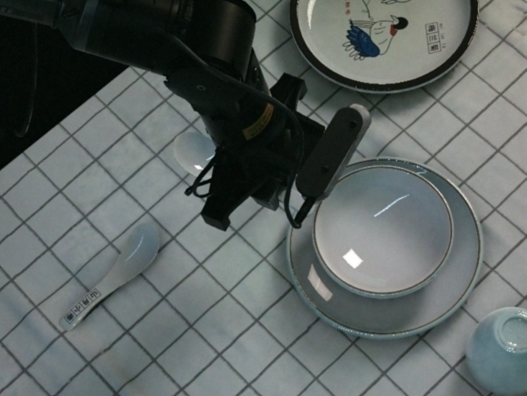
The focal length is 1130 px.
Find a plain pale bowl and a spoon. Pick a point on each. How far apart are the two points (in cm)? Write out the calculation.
Plain pale bowl: at (405, 217), depth ≈ 105.3 cm
Spoon: at (139, 260), depth ≈ 108.3 cm
Offset in the image plane ≈ 25.3 cm
Depth offset = 108.3 - 105.3 = 3.0 cm
Straight-line distance = sqrt(offset in the image plane^2 + depth offset^2) = sqrt(25.3^2 + 3.0^2) = 25.5 cm
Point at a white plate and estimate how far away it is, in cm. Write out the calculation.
Position in the image: (378, 27)
Edges: (289, 23), (477, 23)
Size in pixels = 477 - 289 = 188 px
Actual size ≈ 18.5 cm
Depth = focal length * actual size / size in pixels = 1130 * 18.5 / 188 = 111.2 cm
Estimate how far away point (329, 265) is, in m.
1.02
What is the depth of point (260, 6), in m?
1.18
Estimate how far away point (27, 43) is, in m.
1.25
